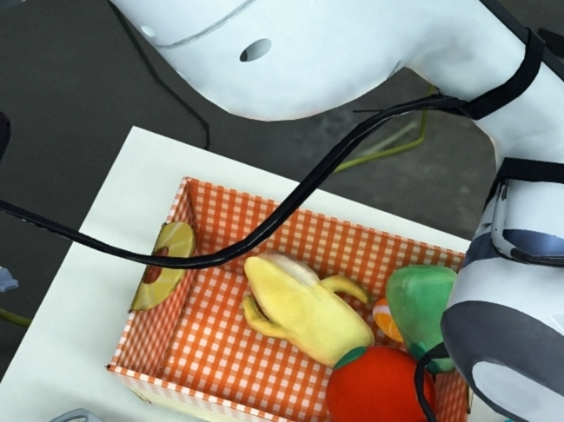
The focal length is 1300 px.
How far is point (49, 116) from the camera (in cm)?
212.5
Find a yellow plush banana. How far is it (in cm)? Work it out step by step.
Pixel: (318, 334)
Edges: (247, 277), (374, 340)
Size in pixels = sqrt((374 - 247)^2 + (340 - 277)^2) = 142 px
Actual size: about 11.3 cm
Distance = focal length * actual size / size in pixels = 1300 * 11.3 / 142 = 103.5 cm
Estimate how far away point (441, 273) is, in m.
1.00
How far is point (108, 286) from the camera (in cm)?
110.5
